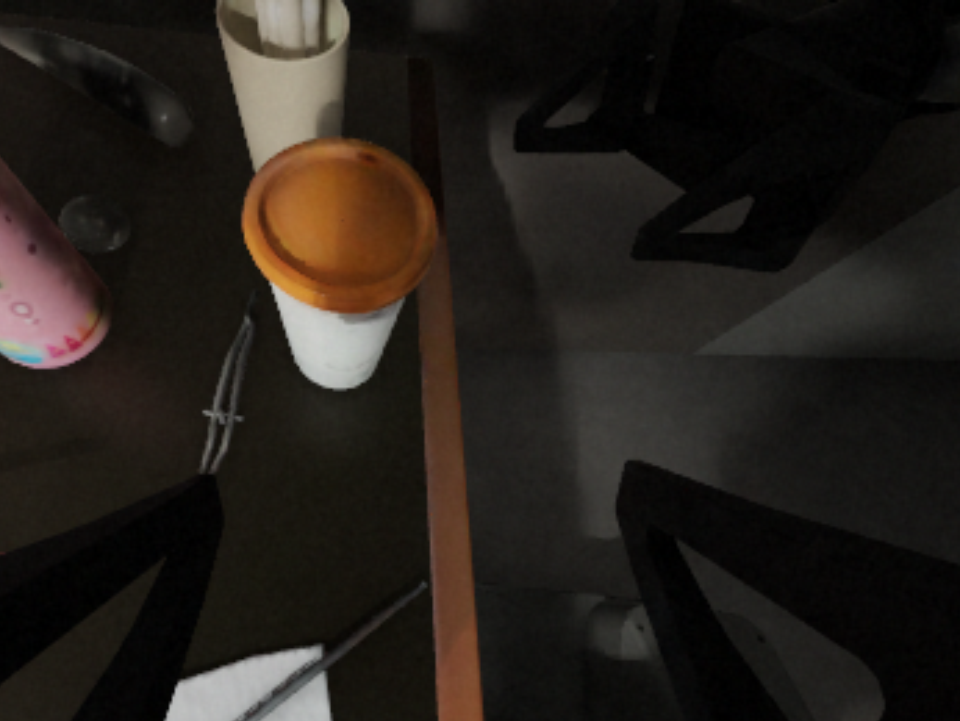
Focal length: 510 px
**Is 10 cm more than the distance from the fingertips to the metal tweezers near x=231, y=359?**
no

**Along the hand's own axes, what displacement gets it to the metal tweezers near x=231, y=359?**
10.9 cm to the left, 4.8 cm down and 18.8 cm forward

